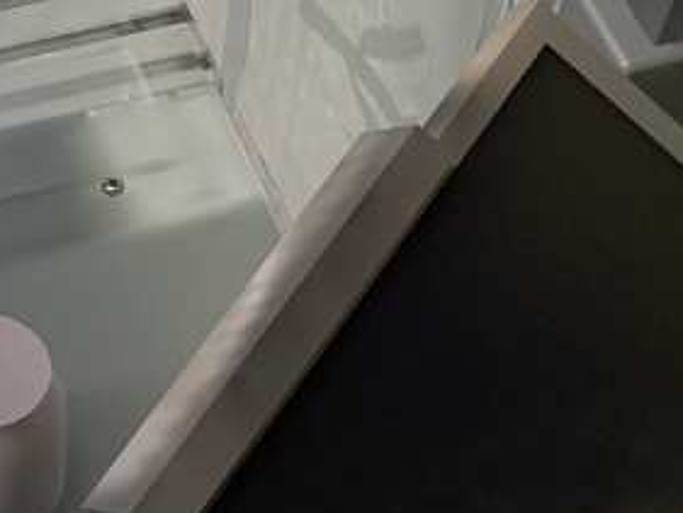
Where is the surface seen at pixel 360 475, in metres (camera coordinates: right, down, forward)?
(0.004, 0.040, 0.354)

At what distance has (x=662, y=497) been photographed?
392mm

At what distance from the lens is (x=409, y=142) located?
359mm

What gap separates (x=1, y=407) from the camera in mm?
694

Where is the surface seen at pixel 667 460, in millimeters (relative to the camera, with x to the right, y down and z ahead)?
(66, 41, 393)

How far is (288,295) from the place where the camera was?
345 millimetres

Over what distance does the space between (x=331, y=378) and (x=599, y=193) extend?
7.2cm

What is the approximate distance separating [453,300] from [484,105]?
0.04 m

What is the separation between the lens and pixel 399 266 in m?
0.36

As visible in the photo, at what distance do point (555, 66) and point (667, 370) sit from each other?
6.6 cm

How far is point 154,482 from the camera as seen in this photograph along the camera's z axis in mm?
329

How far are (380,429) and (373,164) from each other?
0.161ft

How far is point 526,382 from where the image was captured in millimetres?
375

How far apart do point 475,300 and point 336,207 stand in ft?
0.11

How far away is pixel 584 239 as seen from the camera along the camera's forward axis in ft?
1.26

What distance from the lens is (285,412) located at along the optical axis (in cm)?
34.6

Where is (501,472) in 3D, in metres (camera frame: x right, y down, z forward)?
(0.031, 0.041, 0.371)
